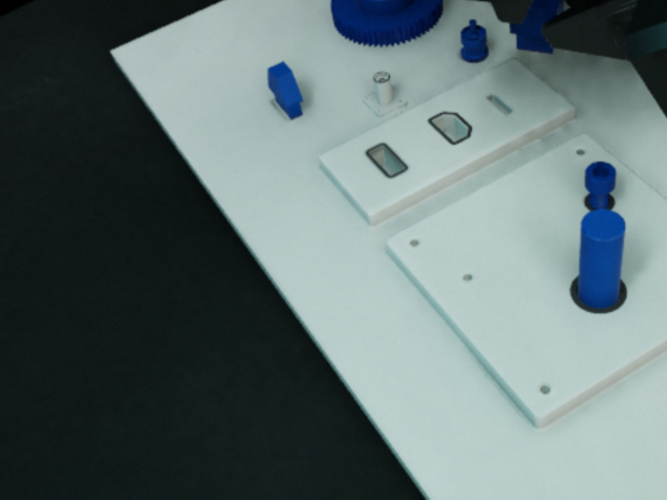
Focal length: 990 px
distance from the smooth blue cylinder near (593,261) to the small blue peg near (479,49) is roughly eighteen centimetres
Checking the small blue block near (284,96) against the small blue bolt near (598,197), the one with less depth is the small blue bolt.
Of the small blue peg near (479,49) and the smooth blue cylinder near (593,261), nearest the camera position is the smooth blue cylinder.
